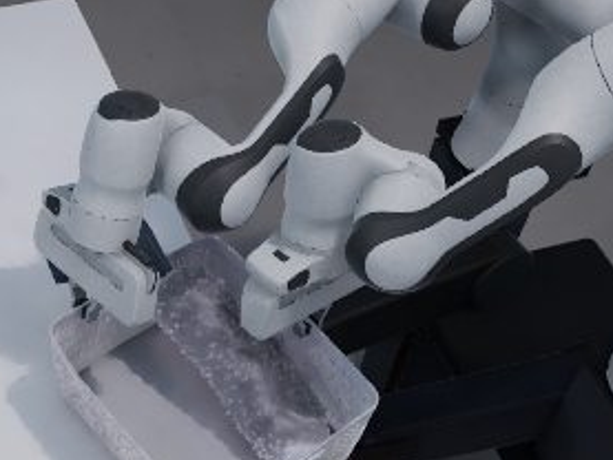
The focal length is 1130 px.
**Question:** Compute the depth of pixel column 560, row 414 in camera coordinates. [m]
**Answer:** 1.81 metres

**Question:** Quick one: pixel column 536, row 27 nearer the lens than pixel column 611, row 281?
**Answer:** yes

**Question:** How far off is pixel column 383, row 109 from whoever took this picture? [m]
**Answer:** 3.12 metres

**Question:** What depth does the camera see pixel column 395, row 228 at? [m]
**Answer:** 1.19 metres

